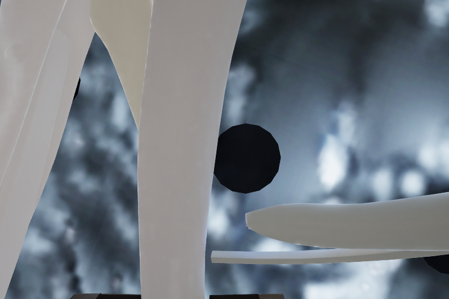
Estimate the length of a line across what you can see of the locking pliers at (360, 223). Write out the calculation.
Physical size: about 1.1 cm
Edge pixels: (359, 203), (364, 261)
Size in the image = sqrt((364 - 359)^2 + (261 - 203)^2) = 58 px
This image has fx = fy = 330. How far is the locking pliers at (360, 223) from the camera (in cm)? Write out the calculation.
Depth = focal length * physical size / size in the image = 330 * 1.1 / 58 = 6.3 cm
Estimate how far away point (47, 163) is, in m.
0.072
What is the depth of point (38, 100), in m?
0.063
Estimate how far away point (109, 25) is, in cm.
6.5
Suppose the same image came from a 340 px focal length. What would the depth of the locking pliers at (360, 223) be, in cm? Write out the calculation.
Depth = focal length * physical size / size in the image = 340 * 1.1 / 58 = 6.4 cm
